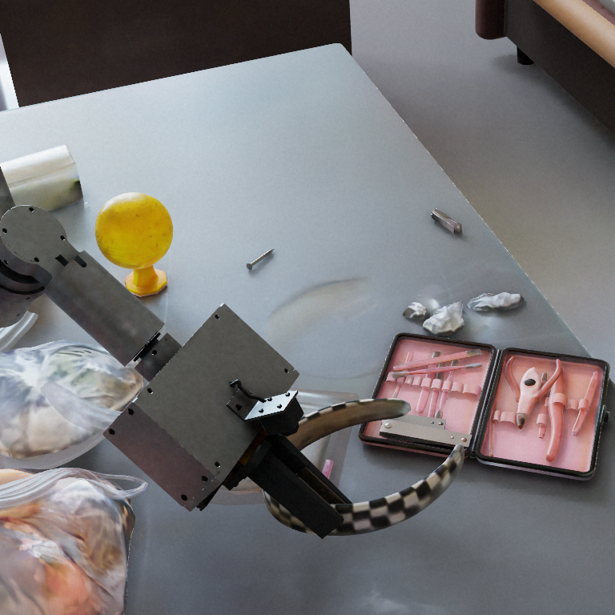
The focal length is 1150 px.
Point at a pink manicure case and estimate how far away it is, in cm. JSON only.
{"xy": [521, 448], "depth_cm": 100.4}
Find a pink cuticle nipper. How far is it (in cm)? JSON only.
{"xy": [528, 386], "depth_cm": 105.5}
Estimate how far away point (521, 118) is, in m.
2.348
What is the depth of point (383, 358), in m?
1.115
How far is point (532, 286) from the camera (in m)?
1.187
